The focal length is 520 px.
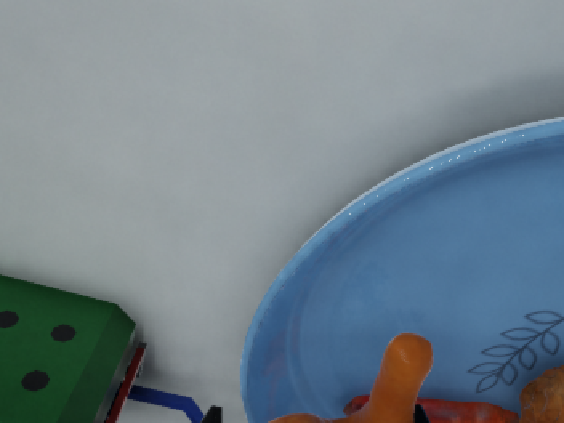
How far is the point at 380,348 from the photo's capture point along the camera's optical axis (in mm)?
189

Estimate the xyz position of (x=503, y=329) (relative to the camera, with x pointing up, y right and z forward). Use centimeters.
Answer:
(-4.2, 7.9, 17.7)

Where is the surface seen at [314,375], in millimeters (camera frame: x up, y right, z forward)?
(-63, 13, 196)

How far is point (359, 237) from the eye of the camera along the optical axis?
0.520 feet

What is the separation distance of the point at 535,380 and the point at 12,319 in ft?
0.605

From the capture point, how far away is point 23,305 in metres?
0.184

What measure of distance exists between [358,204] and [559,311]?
0.098m

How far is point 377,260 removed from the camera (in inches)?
6.53

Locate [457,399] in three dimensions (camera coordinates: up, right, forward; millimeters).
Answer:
(-76, 71, 202)

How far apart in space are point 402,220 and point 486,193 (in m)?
0.026

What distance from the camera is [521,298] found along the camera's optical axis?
0.169 meters

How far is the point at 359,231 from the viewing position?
0.155 metres

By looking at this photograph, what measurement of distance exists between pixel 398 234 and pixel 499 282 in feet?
0.130

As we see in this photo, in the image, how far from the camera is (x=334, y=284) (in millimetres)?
172

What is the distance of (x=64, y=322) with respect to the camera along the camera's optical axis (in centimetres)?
18.3

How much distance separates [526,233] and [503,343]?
0.165ft

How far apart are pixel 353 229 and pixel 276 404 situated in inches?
2.99

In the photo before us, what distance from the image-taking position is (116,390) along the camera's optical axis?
0.199m
